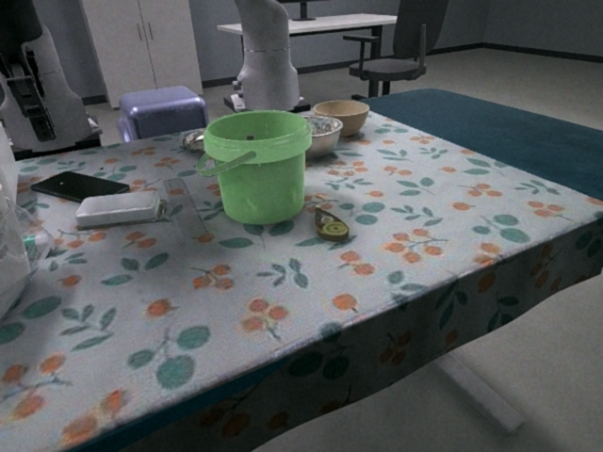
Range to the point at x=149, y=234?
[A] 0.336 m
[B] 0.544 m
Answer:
[B] 0.544 m
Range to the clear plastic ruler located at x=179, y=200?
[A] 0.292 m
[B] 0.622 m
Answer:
[B] 0.622 m
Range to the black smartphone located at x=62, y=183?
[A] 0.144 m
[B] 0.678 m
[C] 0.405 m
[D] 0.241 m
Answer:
[B] 0.678 m
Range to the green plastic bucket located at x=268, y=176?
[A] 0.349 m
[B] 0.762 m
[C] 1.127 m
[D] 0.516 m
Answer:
[D] 0.516 m
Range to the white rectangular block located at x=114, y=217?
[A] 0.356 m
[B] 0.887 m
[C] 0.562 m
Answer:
[C] 0.562 m
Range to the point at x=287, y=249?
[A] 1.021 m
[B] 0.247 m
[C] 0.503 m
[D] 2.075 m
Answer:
[C] 0.503 m
